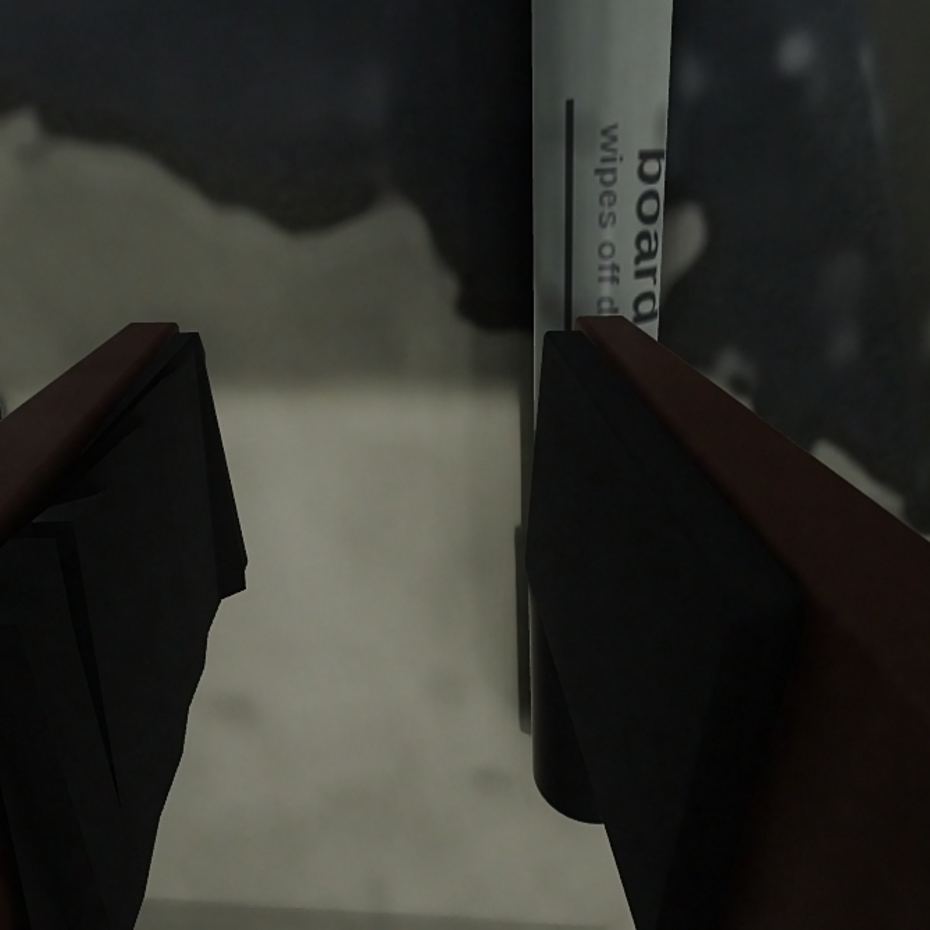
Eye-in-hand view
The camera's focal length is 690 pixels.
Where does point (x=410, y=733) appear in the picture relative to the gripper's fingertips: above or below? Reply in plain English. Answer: In the picture, point (x=410, y=733) is below the gripper's fingertips.
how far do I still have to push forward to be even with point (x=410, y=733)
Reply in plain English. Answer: Along where the gripper points, the separation between its tips and point (x=410, y=733) is 40 millimeters.
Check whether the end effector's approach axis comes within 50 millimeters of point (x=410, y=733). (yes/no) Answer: No.
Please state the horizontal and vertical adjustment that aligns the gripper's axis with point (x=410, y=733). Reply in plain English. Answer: The sideways and vertical offset from the gripper's axis to point (x=410, y=733) is 6 millimeters to the right and 83 millimeters down.
